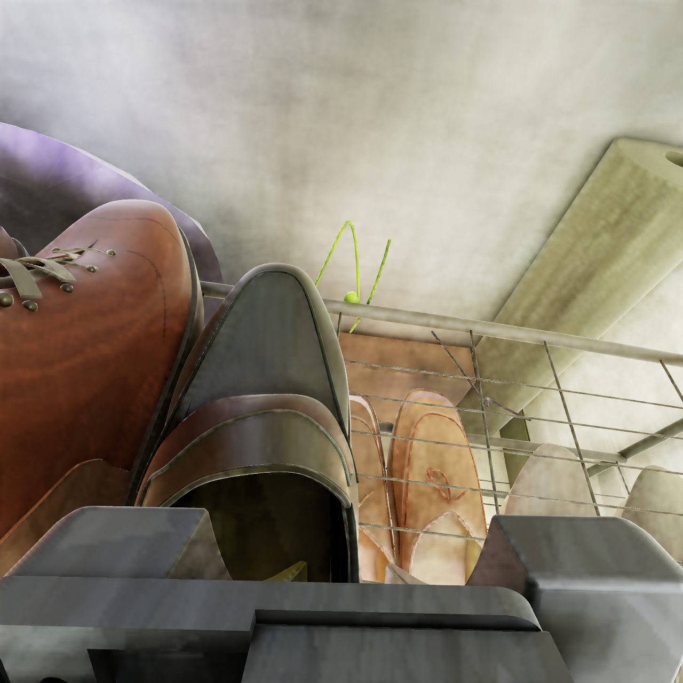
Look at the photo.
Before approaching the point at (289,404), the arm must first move 0.9 inches left and 2.5 inches up.
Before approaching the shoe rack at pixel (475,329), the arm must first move 4.3 inches right and 1.8 inches up.
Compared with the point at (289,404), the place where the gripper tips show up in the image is lower.
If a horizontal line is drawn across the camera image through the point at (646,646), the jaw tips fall above it.
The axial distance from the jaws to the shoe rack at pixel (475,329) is 7.5 inches.
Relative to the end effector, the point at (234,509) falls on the left.
